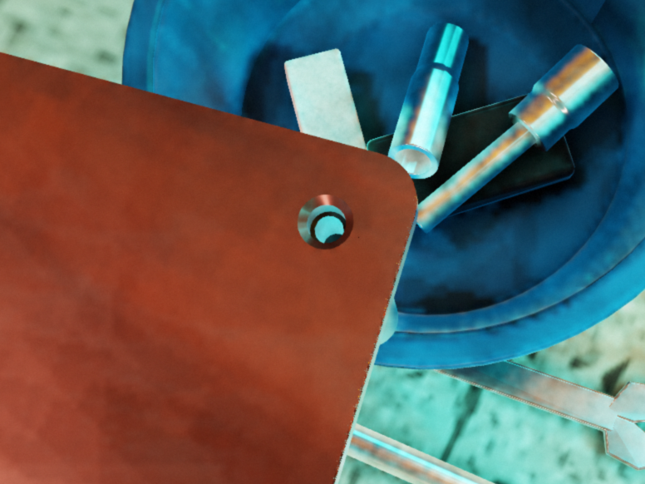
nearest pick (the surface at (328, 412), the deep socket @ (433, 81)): The surface at (328, 412)
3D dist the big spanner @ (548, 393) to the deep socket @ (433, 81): 14 centimeters
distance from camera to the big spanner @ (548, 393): 51 centimeters
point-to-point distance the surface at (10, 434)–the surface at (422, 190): 29 centimeters
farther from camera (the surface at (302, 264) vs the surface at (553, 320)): The surface at (553, 320)
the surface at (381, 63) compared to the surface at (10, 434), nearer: The surface at (10, 434)
